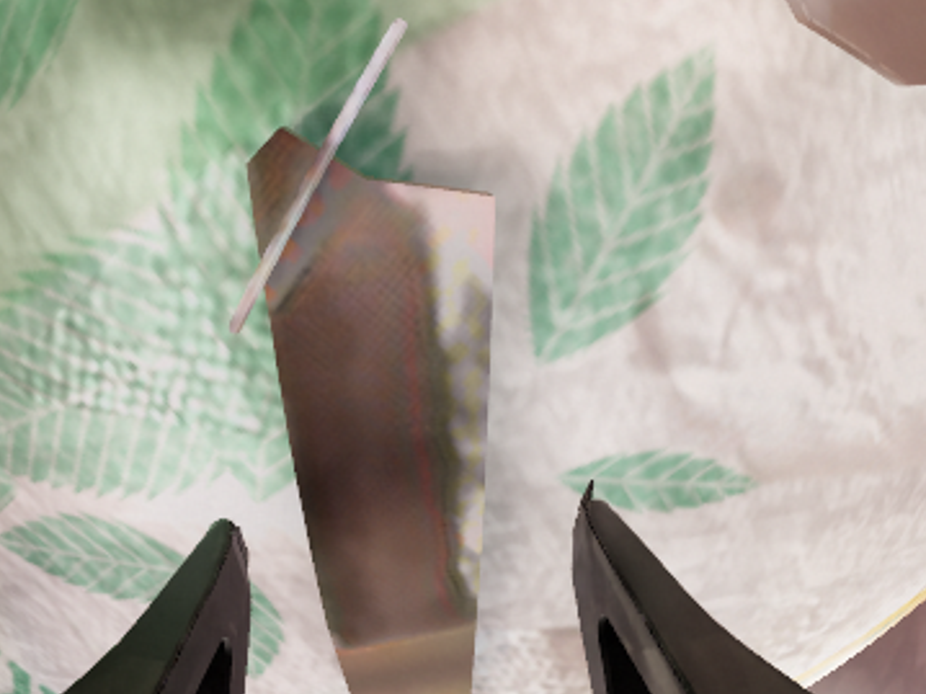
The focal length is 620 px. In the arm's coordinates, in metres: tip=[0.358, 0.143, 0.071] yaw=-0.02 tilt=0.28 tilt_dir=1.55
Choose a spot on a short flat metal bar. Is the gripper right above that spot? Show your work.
Short flat metal bar: pixel (370, 331)
Spot straight below the gripper: (409, 511)
Gap right in the image ≈ -0.005 m
Gap up in the image ≈ 0.035 m
Image right, in the arm's axes = (cos(yaw), sin(yaw)) = (cos(-0.02), sin(-0.02)) = (1.000, -0.020)
Image up, in the arm's axes = (-sin(yaw), cos(yaw)) = (0.020, 1.000)
Move = gap right × image right + gap up × image up = -0.005 × (1.000, -0.020) + 0.035 × (0.020, 1.000) = (-0.004, 0.035) m
New position = tip + move = (0.358, 0.143) + (-0.004, 0.035) = (0.354, 0.178) m
Length of the move = √((-0.004)² + 0.035²) = 0.035 m
Lined up (within 0.02 m)? 0.035 ≥ 0.02, so no
